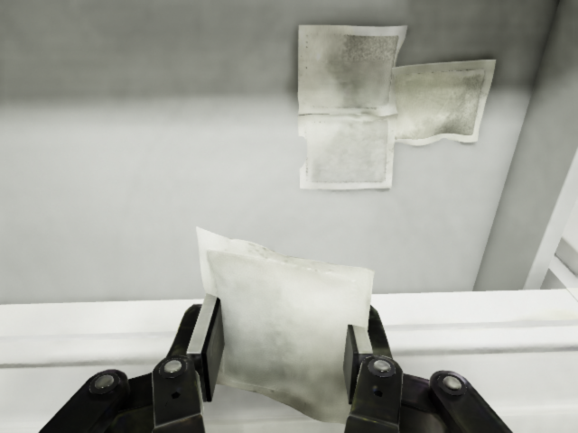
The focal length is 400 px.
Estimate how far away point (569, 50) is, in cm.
26.6
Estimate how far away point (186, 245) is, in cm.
37.4
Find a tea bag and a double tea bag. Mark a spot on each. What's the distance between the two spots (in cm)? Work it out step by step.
Tea bag: pixel (448, 98), depth ≈ 30.0 cm
Double tea bag: pixel (353, 80), depth ≈ 29.0 cm
Gap in the image plane ≈ 7.3 cm
Depth gap = 30.0 - 29.0 = 1.0 cm
Total distance = √(gap in the image plane² + depth gap²) = √(7.3² + 1.0²) = 7.4 cm
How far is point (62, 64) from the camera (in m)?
0.288
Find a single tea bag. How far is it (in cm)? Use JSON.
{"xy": [280, 295], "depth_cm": 13.6}
